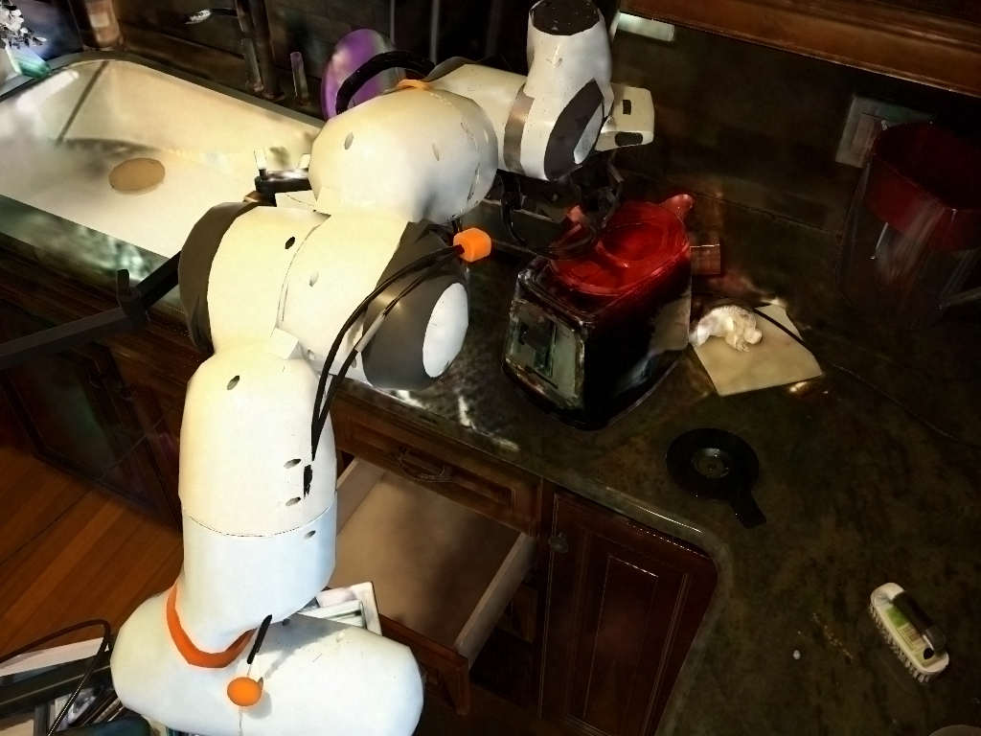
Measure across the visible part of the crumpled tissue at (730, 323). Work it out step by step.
True size ≈ 8.7 cm
Edges: (693, 320), (755, 326)
Apparent size = √((755 − 693)² + (326 − 320)²) = 62 px
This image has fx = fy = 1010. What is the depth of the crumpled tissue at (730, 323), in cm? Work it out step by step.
Distance = focal length × true size ÷ apparent size = 1010 × 8.7 ÷ 62 = 141.7 cm
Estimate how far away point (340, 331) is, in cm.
65.8
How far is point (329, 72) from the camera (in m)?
1.468
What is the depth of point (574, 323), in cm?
122.7
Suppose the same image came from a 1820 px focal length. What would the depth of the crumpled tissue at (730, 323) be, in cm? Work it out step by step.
Distance = focal length × true size ÷ apparent size = 1820 × 8.7 ÷ 62 = 255.4 cm
